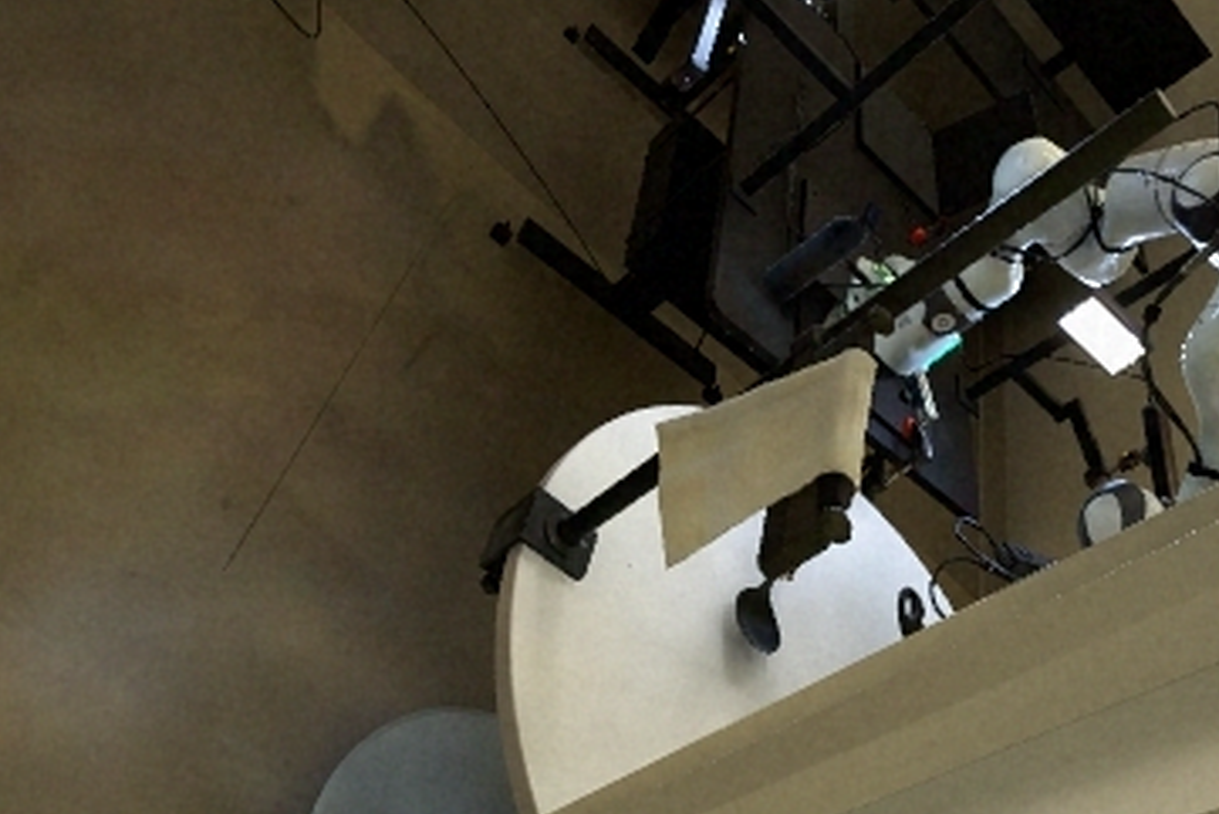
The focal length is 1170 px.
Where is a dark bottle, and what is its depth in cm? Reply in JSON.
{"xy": [785, 275], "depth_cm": 169.3}
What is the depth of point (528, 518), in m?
1.203
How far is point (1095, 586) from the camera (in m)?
0.363
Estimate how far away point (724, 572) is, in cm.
141.2
